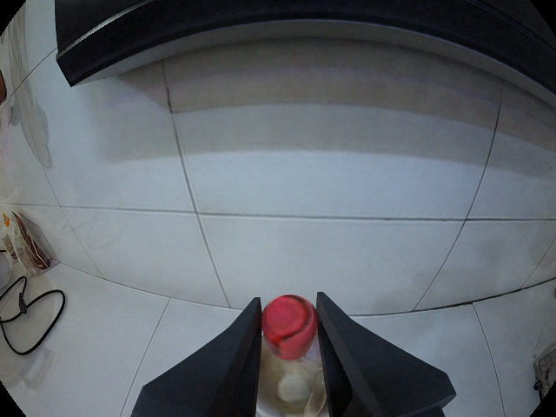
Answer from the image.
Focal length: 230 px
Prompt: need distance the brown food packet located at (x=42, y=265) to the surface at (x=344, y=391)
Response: approx. 31.9 inches

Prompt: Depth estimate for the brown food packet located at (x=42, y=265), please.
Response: approx. 15.5 inches

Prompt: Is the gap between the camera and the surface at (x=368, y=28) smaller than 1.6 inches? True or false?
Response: false

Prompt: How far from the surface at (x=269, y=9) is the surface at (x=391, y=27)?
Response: approx. 2.6 inches

